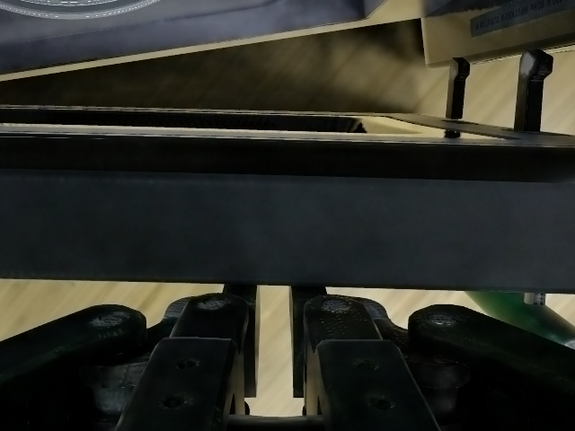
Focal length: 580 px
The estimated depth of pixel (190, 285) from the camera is 38.8 cm.
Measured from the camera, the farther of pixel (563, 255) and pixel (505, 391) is pixel (563, 255).
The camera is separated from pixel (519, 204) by 12.0 cm.
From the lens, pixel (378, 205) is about 12.0 cm away.
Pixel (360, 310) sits 10.5 cm from the camera.
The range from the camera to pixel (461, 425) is 10.2 cm.
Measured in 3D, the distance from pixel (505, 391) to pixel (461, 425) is 1.1 cm.
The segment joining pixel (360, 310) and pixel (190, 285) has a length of 29.6 cm.
